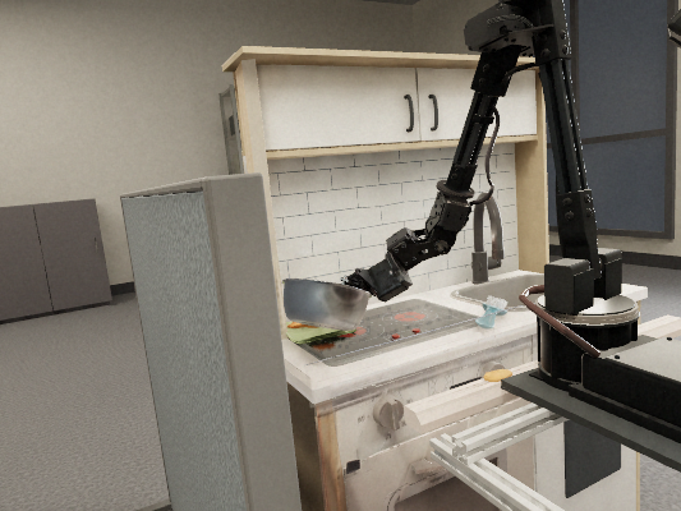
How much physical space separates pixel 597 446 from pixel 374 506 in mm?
457

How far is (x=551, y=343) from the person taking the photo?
489 millimetres

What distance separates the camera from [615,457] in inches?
34.62

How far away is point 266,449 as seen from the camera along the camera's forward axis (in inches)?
15.55

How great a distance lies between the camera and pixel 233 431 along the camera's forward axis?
417 millimetres

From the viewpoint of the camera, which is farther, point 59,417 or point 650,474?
point 59,417

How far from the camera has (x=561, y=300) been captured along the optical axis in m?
0.468

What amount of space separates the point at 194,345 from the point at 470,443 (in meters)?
0.302

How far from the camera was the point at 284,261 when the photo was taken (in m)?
0.838

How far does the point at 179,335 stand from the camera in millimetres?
638

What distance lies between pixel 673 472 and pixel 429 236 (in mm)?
1242

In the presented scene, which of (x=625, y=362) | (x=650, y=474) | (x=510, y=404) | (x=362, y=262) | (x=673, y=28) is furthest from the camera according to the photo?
(x=650, y=474)

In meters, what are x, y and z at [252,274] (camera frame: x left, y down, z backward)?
(0.068, 0.014, -0.375)

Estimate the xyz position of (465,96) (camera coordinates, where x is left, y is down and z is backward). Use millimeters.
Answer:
(-233, -296, -905)

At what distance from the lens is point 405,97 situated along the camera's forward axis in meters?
0.840

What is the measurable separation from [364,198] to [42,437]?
1.750 meters

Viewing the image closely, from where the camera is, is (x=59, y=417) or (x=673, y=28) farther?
(x=59, y=417)
